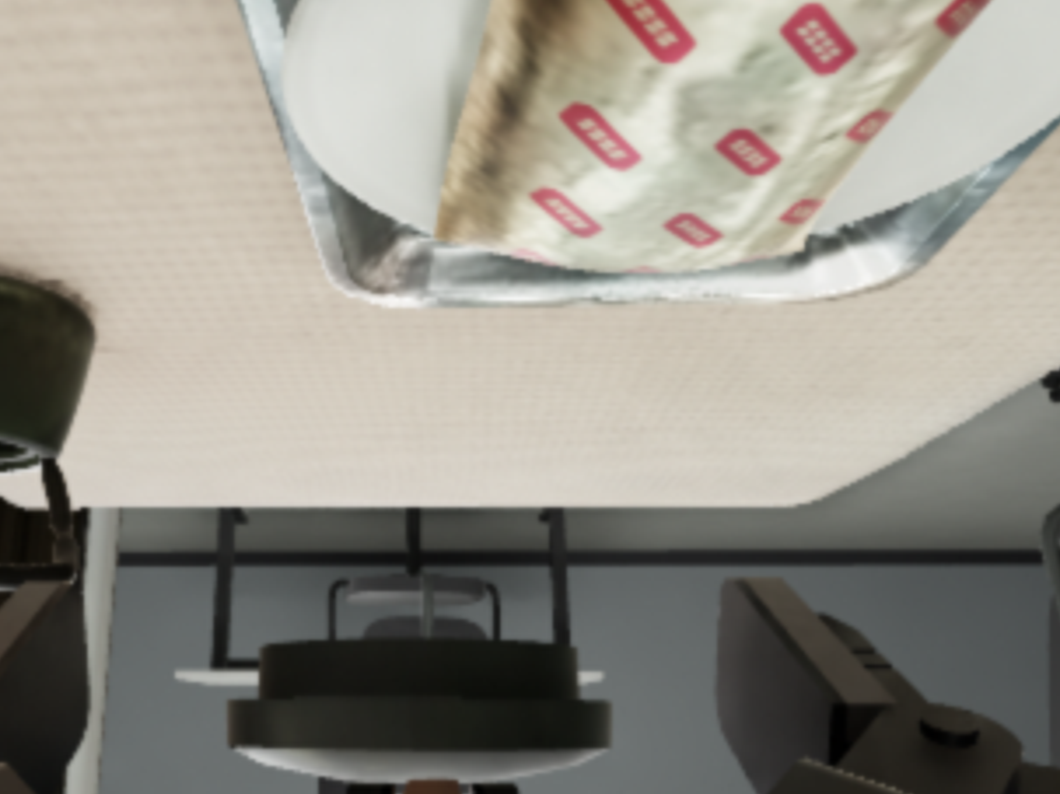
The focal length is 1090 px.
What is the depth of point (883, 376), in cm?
52.2
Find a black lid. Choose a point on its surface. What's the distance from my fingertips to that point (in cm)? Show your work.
Where the fingertips would meet: pixel (401, 629), depth ≈ 15.2 cm
Black lid: pixel (404, 683), depth ≈ 15.3 cm
Forward = object depth − fingertip depth = 15.3 − 15.2 = 0.1 cm
Right of the fingertips ≈ 0.0 cm
Down from the fingertips ≈ 0.8 cm
Total distance = √(forward² + right² + down²) = √(0.1² + 0.0² + 0.8²) = 0.8 cm
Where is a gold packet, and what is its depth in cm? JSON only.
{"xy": [659, 138], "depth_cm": 23.3}
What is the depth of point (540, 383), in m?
0.534
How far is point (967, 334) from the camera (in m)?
0.466
